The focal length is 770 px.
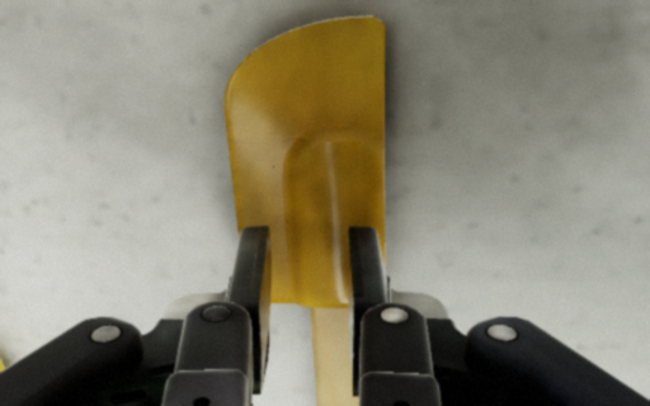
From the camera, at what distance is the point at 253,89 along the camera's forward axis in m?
0.174

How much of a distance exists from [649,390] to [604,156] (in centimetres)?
7.2

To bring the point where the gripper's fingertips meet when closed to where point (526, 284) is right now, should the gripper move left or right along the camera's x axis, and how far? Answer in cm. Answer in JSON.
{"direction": "right", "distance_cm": 5.6}

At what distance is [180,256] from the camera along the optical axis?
198mm

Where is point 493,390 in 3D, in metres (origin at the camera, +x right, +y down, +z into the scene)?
(0.028, 0.032, 0.130)

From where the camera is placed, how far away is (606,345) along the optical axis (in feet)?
0.684

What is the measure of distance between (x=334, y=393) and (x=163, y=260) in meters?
0.058

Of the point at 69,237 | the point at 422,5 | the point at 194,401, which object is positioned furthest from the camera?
the point at 69,237

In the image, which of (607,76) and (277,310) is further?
(277,310)

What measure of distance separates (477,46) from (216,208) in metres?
0.074

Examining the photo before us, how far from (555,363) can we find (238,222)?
88mm

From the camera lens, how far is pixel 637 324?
0.206 metres

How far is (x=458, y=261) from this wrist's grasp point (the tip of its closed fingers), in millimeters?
40

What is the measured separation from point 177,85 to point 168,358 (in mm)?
71

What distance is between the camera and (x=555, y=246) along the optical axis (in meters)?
0.197

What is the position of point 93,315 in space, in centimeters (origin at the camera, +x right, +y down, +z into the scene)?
(-6.2, 3.0, 20.4)

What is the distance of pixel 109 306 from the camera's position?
8.01 inches

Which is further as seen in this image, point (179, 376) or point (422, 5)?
point (422, 5)

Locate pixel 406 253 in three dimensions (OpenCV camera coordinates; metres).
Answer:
(0.021, 0.013, 0.197)

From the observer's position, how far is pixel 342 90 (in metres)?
0.174

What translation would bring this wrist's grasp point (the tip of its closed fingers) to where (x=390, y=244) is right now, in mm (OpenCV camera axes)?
(20, -5, 12)

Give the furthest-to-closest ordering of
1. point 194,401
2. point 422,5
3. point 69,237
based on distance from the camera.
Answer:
1. point 69,237
2. point 422,5
3. point 194,401

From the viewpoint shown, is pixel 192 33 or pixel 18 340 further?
pixel 18 340

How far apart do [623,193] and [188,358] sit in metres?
0.119

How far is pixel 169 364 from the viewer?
5.26 inches

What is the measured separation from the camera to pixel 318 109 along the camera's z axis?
17.6 cm

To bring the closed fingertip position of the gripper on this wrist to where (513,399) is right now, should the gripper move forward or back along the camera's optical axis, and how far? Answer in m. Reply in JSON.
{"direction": "back", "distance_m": 0.052}
